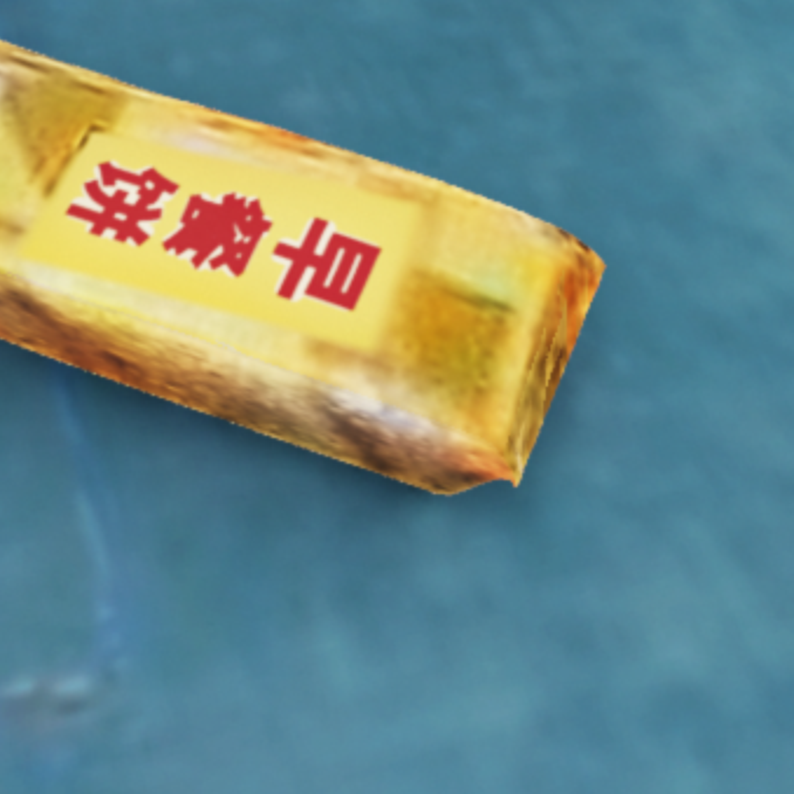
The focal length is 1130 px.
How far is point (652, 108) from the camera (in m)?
0.323
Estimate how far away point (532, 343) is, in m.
0.239
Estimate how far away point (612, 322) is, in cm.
28.8
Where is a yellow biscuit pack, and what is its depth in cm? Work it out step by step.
Location: (92, 235)
Endpoints: (95, 374), (190, 103)
Span in the image = √((190 − 95)² + (374 − 103)²) = 287 px
Actual span ≈ 6.7 cm
Depth = focal length × actual span ÷ span in the image = 1130 × 6.7 ÷ 287 = 26.4 cm
